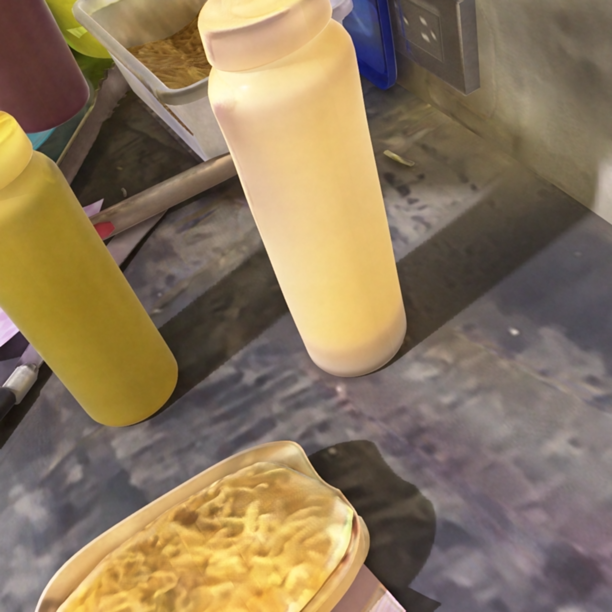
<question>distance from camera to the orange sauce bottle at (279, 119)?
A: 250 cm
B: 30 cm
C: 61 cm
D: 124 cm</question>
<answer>B</answer>
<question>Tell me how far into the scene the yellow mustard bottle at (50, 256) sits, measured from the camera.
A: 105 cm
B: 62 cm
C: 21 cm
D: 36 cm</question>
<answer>D</answer>
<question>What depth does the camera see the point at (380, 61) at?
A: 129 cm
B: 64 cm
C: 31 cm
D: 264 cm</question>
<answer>B</answer>
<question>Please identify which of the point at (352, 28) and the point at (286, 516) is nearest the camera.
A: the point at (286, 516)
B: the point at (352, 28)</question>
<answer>A</answer>
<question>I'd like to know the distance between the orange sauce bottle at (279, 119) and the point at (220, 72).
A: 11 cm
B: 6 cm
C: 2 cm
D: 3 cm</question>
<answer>D</answer>
